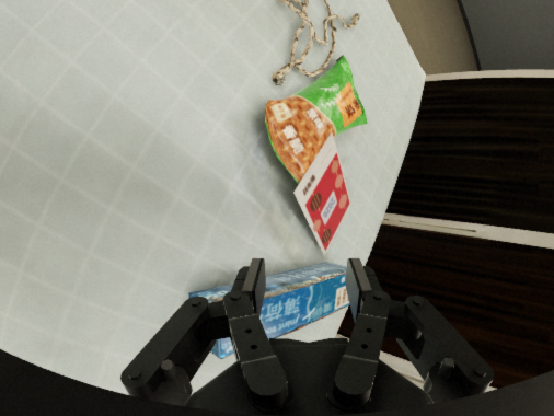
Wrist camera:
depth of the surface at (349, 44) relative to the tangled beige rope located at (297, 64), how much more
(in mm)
About 83 mm
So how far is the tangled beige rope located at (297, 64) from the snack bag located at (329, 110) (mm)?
About 69 mm
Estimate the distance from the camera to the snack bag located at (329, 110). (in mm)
About 322 mm
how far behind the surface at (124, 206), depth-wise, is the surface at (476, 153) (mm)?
About 503 mm
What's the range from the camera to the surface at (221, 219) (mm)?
About 291 mm
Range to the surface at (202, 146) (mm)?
About 269 mm
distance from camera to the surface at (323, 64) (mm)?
About 368 mm
